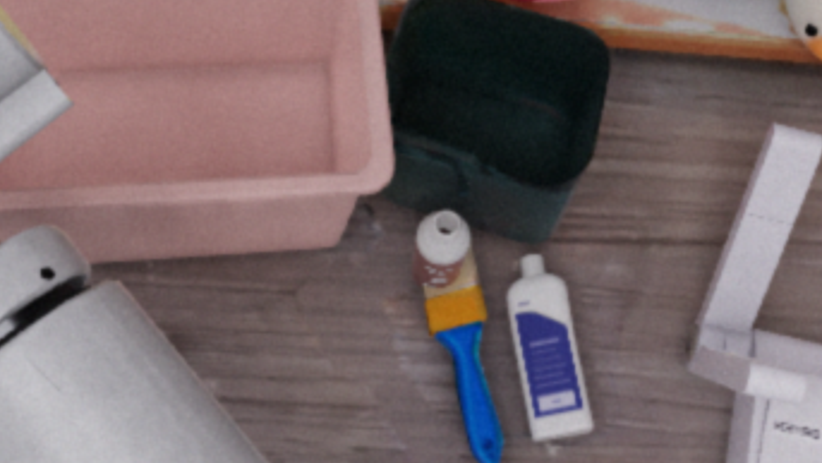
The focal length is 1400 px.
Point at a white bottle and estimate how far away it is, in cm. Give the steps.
Position in the image: (549, 404)
Edges: (532, 275), (563, 436)
Apparent span = sqrt((563 - 532)**2 + (436 - 275)**2) = 164 px
Physical span ~ 12.4 cm
Depth = focal length * physical span / apparent span = 1400 * 12.4 / 164 = 105.9 cm
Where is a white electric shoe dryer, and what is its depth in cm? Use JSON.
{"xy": [775, 385], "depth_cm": 89.0}
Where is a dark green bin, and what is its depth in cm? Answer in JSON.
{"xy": [468, 89], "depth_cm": 116.2}
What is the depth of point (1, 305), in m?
0.45
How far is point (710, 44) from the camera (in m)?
1.18
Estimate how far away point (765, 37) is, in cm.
118.1
